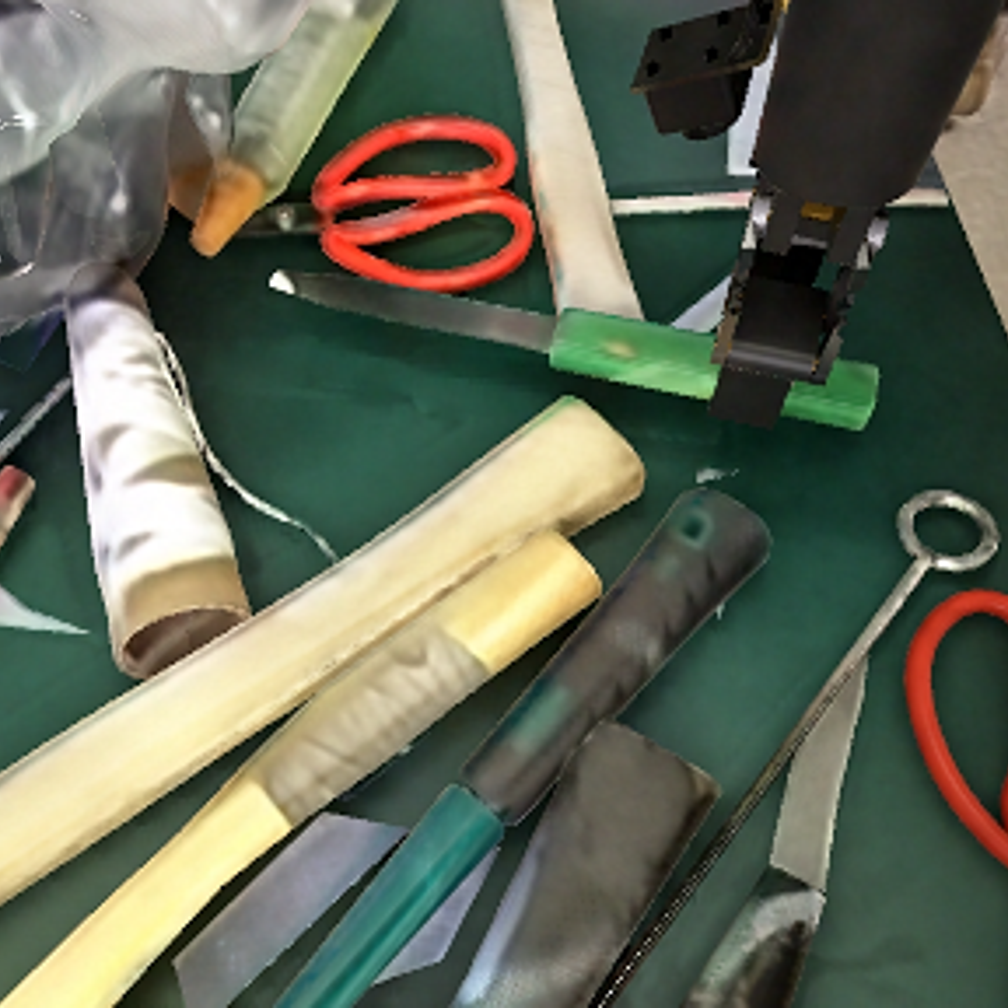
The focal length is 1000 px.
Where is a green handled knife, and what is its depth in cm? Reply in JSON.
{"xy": [607, 351], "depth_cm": 37.3}
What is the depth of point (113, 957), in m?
0.281
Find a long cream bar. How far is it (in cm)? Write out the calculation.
Pixel: (351, 621)
Endpoints: (143, 682), (200, 769)
Size in the image = sqrt((200 - 143)^2 + (769 - 682)^2) = 104 px
Physical size ≈ 3.4 cm
Distance from the camera = focal length * physical size / size in the image = 1000 * 3.4 / 104 = 32.7 cm
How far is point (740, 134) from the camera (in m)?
0.483
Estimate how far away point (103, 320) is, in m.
0.402
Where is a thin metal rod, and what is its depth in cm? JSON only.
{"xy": [775, 771], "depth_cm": 32.0}
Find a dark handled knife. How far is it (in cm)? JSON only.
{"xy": [764, 946], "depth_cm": 28.9}
